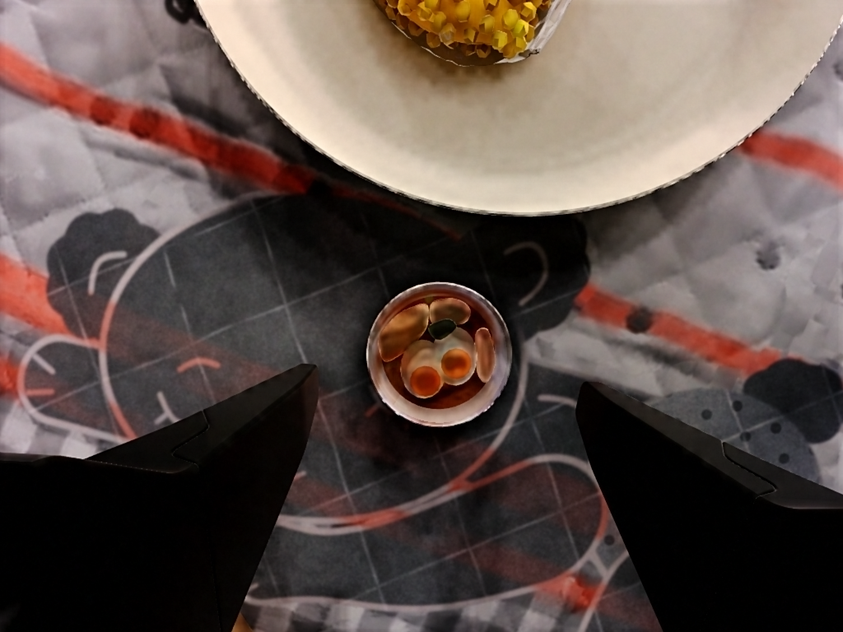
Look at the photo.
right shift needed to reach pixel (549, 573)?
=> Yep
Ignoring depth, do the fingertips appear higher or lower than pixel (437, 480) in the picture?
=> The fingertips are higher in the picture.
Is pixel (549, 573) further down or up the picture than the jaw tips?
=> In the picture, pixel (549, 573) appears further down.
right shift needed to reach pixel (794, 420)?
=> Yep
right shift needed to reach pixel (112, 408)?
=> Nope
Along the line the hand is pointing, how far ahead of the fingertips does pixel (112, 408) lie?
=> Along the gripper's pointing direction, pixel (112, 408) lies ahead of the fingertips by 1.1 inches.
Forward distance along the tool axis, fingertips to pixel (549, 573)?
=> Pixel (549, 573) lies ahead of the gripper tips, along the gripper axis, by 0.5 inches.
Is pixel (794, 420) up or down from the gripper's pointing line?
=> To aim directly at pixel (794, 420), the end effector must shift, in its own frame, down.
